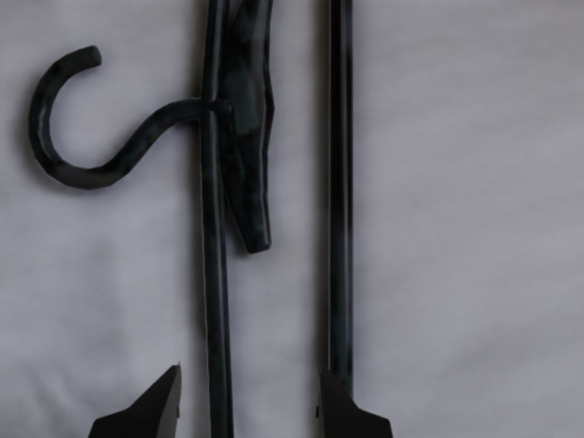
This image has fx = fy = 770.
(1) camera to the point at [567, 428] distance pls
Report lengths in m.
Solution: 0.219 m.
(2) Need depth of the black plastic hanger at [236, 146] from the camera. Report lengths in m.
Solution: 0.240 m.
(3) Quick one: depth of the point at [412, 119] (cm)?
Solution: 23.8 cm.
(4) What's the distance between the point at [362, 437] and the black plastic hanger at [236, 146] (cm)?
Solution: 12.1 cm.
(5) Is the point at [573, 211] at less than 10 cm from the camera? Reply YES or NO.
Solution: NO.
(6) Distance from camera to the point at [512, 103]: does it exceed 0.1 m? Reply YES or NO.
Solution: YES.
